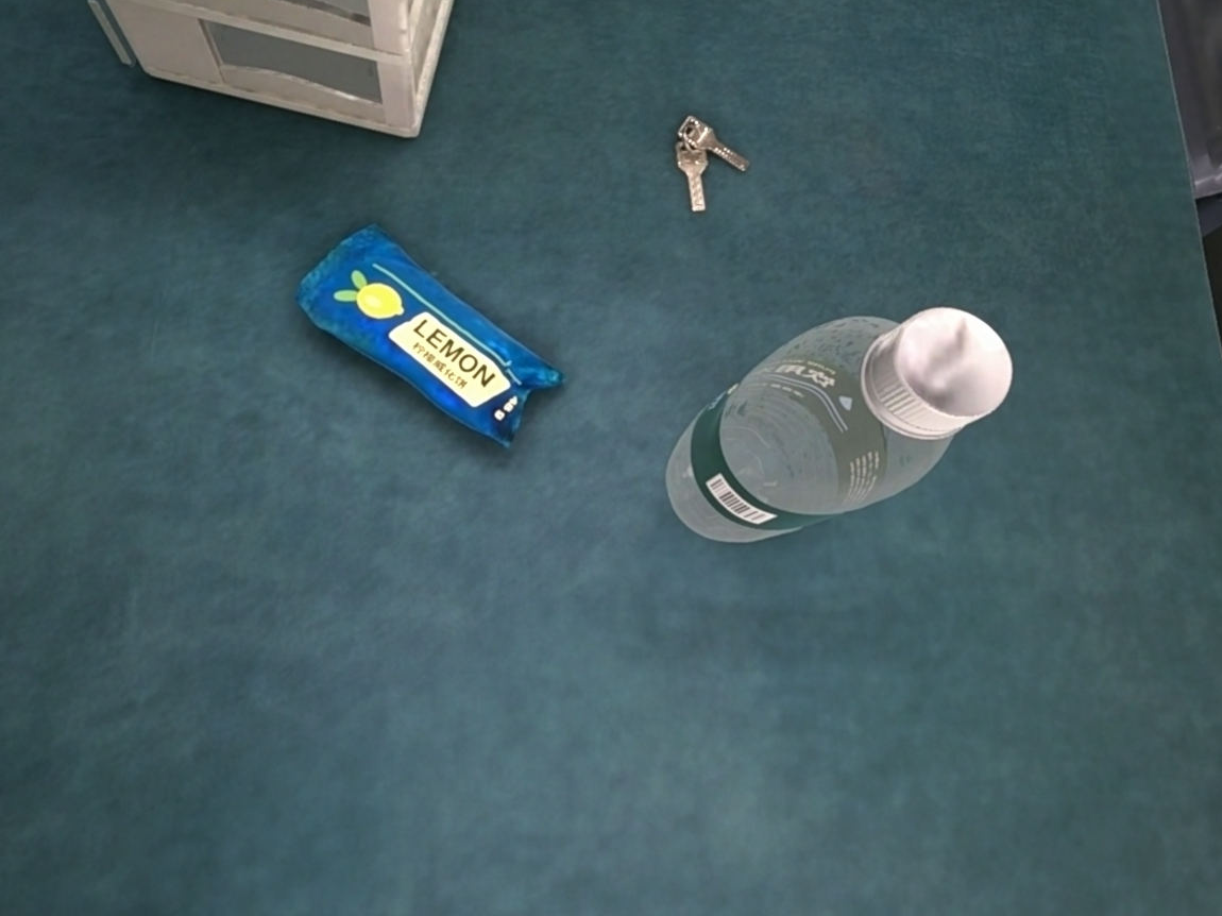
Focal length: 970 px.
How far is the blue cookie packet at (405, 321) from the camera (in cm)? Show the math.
Real size ≈ 12.3 cm
Edges: (325, 258), (520, 413)
Apparent size = √((520 - 325)² + (413 - 258)²) = 249 px
Distance = focal length × real size / apparent size = 970 × 12.3 / 249 = 47.9 cm
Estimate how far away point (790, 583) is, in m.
0.47
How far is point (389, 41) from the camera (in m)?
0.45
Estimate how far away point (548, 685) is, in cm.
43.9
